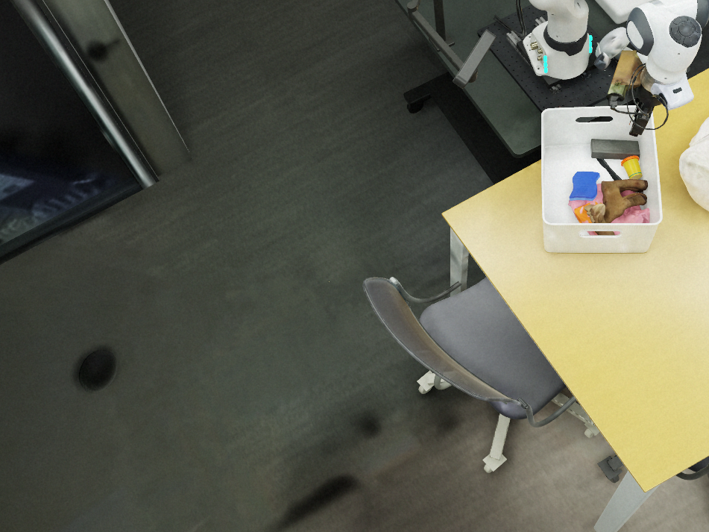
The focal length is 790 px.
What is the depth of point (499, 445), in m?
2.590
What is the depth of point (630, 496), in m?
2.022
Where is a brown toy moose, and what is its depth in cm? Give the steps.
Location: (602, 214)
Edges: (615, 180), (615, 218)
Size in the image = 218 - 180 = 38 px
True size: about 10.7 cm
Distance from the camera = focal length * true size / size in the image = 790 * 10.7 / 38 = 222.4 cm
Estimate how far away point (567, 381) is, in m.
1.979
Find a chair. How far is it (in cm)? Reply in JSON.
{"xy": [500, 354], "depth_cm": 227.7}
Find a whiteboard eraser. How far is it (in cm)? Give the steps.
Location: (607, 145)
Edges: (590, 148), (639, 150)
Size in the image = sqrt((639 - 590)^2 + (150 - 148)^2) = 49 px
True size: about 13.3 cm
Distance from the camera = focal length * true size / size in the image = 790 * 13.3 / 49 = 214.4 cm
